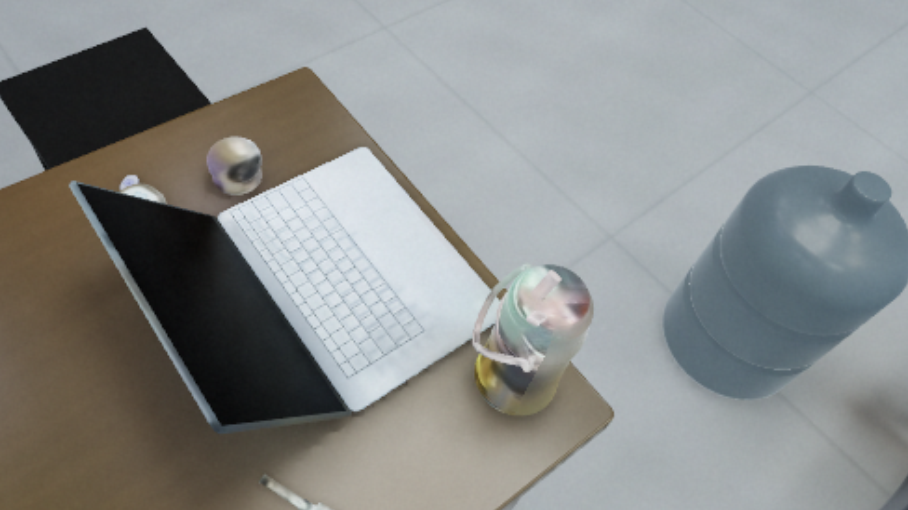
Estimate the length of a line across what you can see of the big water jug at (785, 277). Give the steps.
Real span ≈ 26.9 cm
Edges: (733, 211), (838, 344)
Span in pixels = √((838 - 733)² + (344 - 211)²) = 169 px
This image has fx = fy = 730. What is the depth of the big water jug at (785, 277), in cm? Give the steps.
Distance = focal length × real span / span in pixels = 730 × 26.9 / 169 = 116.2 cm
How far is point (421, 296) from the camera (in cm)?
91.1
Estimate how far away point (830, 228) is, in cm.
108.1
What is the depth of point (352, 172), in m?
1.01
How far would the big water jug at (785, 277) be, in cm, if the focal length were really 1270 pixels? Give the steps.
Distance = focal length × real span / span in pixels = 1270 × 26.9 / 169 = 202.1 cm
